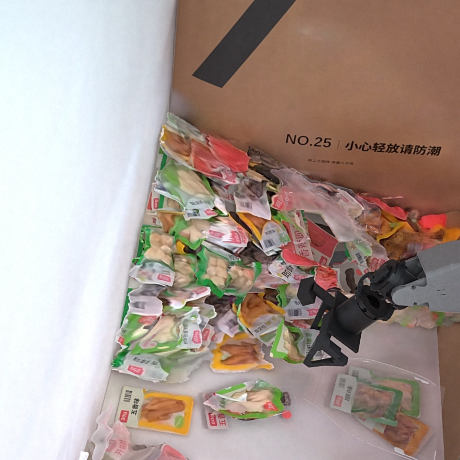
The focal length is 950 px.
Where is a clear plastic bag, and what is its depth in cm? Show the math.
Position in the image: (397, 418)
Endpoints: (307, 376), (439, 427)
Apparent size = sqrt((439 - 307)**2 + (427 - 376)**2) = 142 px
Real size ~ 25.4 cm
Distance from the camera = focal length * real size / apparent size = 950 * 25.4 / 142 = 169.9 cm
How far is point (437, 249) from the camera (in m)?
1.549
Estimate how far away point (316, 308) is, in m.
1.819
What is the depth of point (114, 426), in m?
1.579
